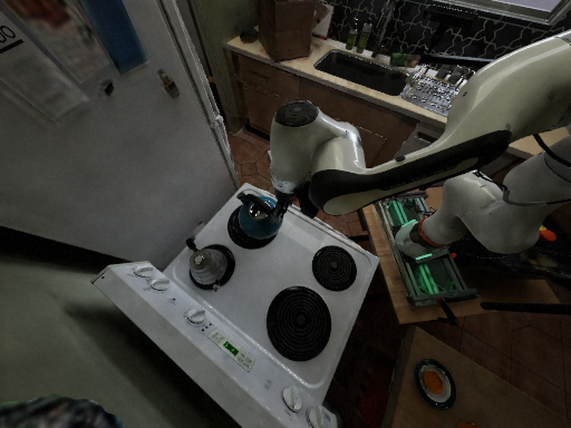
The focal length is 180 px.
the depth at the brown box at (273,20)? Report lengths in m. about 1.269 metres
From this vantage point, how far off is the cabinet drawer at (261,74)? Report lengths in m. about 1.643 metres
How far is the brown box at (273,20) to the refrigerator door at (219,118)? Report lengths in m. about 1.000 metres
In this image, is the refrigerator door at (219,118) over 2 metres away from the camera? Return a boolean. false
Which of the spot at (458,346) and the blue kettle at (245,220) is the camera farther from? the spot at (458,346)
Which object has the greater depth, the spot at (286,155) or the spot at (434,246)? the spot at (434,246)
Depth to the spot at (232,71), please. Report lengths in m. about 1.825 metres
Which is the far one, the spot at (244,244) or the spot at (491,48)? the spot at (491,48)
